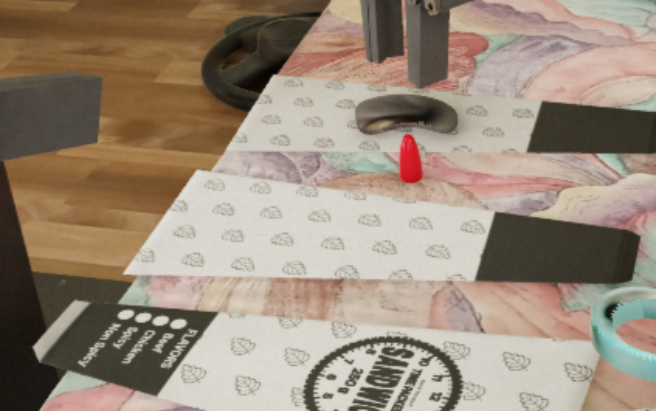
1. what depth is the white paper pack seen at (247, 365) at
(in m) Return JSON.
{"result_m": 0.655}
2. How far from the spot at (639, 284) is the white paper pack seen at (247, 365), in m? Return JSON.
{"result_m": 0.219}
3. How far off is the spot at (639, 284) from whoever took this picture, in m? Return JSON.
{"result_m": 0.681}
4. Compute the depth of the spot at (624, 186) in camera coordinates. (in m) Return JSON.
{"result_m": 0.765}
5. Depth reading at the spot at (220, 61), in m? Return JSON.
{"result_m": 2.646}
6. Give me the range from the camera to the spot at (639, 50). (in m) Return JSON.
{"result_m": 0.920}
